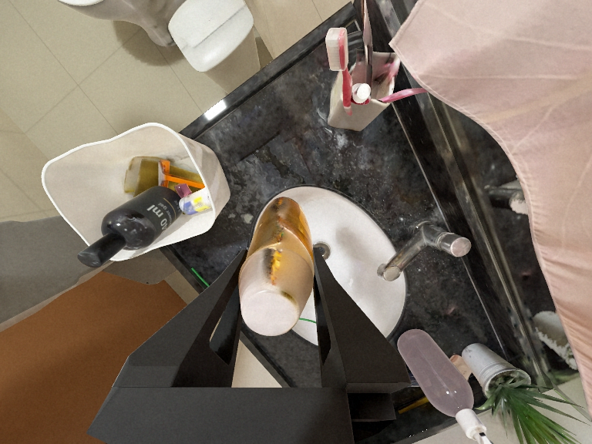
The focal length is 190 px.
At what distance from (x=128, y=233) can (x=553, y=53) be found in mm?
396

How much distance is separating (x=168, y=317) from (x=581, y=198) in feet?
5.449

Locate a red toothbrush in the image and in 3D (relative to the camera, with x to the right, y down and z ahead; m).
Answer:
(347, 82), at (0.048, -0.130, 0.180)

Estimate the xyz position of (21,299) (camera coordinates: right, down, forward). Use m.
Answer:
(-0.523, 0.147, 0.366)

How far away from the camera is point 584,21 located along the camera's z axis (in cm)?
10.3

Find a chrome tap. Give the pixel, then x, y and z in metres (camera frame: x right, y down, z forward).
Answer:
(425, 228), at (0.226, 0.011, 0.335)

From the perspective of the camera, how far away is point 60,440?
0.680m

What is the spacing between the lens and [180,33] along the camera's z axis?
2.392 feet

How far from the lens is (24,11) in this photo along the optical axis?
97.9cm

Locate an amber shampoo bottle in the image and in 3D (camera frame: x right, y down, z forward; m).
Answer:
[289,227], at (-0.004, 0.004, 0.123)

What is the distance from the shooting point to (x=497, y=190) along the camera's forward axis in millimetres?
246

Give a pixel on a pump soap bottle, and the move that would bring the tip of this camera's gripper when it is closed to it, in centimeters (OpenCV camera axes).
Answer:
[428, 359], offset (25.3, 23.0, 22.0)

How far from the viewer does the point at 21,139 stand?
1098 mm

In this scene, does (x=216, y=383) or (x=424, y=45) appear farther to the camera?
(x=424, y=45)

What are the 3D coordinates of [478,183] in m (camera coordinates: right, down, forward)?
(0.253, -0.053, 0.267)

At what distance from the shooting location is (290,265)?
97mm

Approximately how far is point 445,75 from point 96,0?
112.0 centimetres

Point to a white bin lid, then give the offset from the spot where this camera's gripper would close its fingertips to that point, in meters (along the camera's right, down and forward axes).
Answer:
[200,42], offset (-0.352, -0.708, 0.601)

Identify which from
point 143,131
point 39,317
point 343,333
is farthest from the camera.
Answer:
point 39,317

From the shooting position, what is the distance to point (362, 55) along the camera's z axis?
8.16 inches

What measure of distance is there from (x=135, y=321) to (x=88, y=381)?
0.960ft

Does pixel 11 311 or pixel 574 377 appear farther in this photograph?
pixel 11 311
